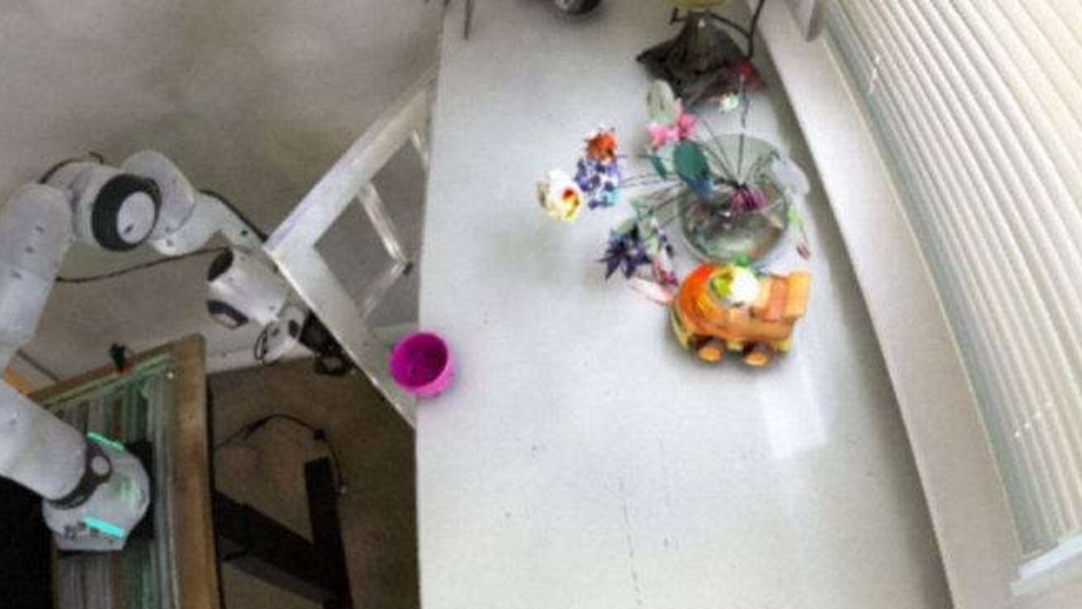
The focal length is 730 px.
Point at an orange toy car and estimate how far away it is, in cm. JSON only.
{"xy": [719, 296], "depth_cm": 62.0}
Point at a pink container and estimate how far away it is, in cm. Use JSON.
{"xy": [417, 355], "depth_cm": 66.9}
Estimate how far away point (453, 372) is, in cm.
66.9
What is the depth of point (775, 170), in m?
0.65
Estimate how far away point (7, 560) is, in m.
0.83
